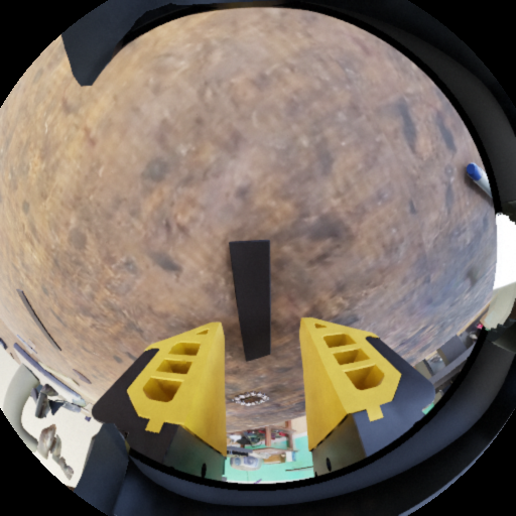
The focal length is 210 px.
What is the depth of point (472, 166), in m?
0.055
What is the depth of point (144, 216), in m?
0.074
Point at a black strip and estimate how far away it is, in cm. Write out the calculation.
Location: (246, 286)
Edges: (235, 301), (271, 299)
Span in pixels = sqrt((271 - 235)**2 + (301 - 299)**2) = 36 px
Actual span ~ 1.6 cm
Depth = focal length * actual span / span in pixels = 210 * 1.6 / 36 = 9.3 cm
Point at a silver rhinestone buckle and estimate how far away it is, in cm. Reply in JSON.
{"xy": [264, 396], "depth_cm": 14.5}
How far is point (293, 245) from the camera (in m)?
0.082
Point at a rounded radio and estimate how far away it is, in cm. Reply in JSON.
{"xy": [237, 464], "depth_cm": 106.0}
